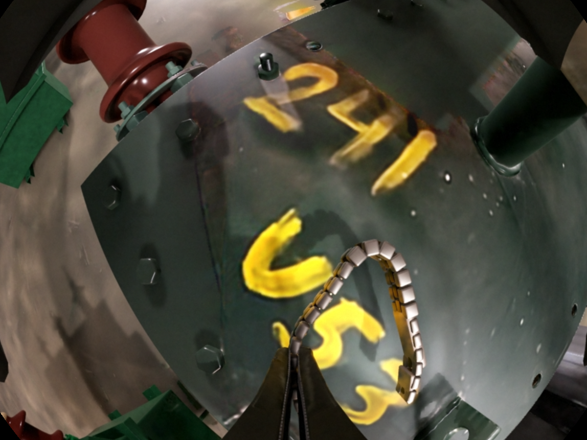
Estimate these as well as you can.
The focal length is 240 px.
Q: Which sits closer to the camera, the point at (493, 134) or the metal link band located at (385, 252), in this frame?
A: the metal link band located at (385, 252)
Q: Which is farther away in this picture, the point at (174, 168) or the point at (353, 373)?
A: the point at (174, 168)
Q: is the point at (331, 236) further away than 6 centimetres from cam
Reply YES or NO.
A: YES
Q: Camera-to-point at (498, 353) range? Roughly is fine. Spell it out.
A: ten centimetres
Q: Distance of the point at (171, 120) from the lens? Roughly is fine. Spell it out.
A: sixteen centimetres
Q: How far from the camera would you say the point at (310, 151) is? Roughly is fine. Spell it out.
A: fourteen centimetres
